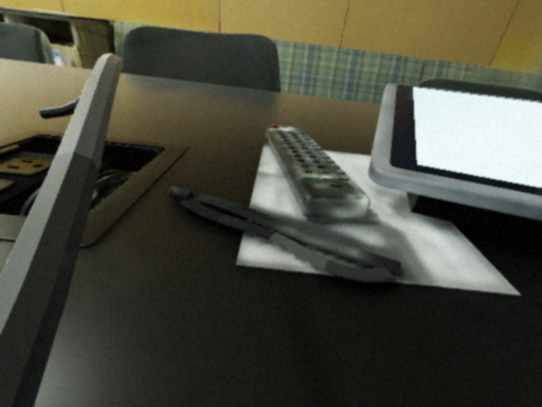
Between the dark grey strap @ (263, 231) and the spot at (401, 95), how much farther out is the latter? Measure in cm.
It's 11.5cm deeper.
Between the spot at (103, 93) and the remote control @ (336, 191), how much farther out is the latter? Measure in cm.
It's 10.6cm deeper.
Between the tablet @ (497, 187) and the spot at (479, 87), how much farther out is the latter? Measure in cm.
It's 66.0cm deeper.
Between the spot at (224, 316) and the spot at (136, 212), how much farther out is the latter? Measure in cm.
It's 5.5cm deeper.
